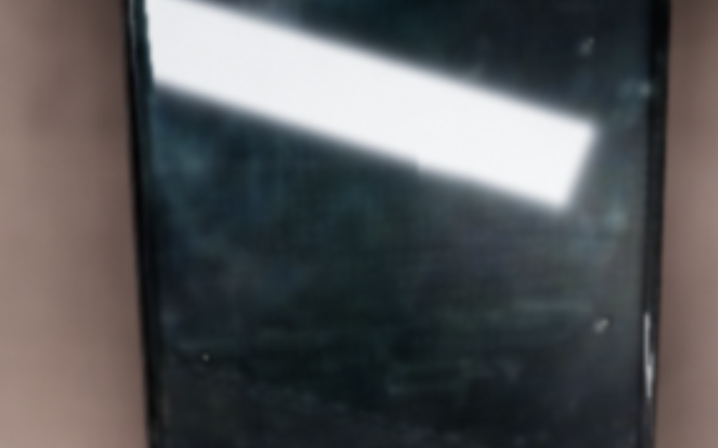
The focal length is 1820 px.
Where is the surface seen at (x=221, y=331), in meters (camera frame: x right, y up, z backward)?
(-0.019, -0.015, -0.246)

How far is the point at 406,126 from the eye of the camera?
23.8cm

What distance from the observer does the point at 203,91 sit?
0.771 feet

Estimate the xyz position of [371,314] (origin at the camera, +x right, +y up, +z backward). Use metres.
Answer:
(0.002, -0.012, -0.246)

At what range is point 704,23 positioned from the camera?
9.91 inches

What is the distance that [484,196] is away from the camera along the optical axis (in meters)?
0.242

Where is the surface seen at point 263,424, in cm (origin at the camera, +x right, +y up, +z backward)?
(-1.3, -2.8, -25.0)

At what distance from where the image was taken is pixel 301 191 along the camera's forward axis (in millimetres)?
240

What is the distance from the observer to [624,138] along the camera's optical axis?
24.1 centimetres

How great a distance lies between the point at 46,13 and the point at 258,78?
34mm

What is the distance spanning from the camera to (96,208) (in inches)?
10.05

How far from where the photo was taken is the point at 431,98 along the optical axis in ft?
0.779

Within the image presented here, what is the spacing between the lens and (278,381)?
0.815ft
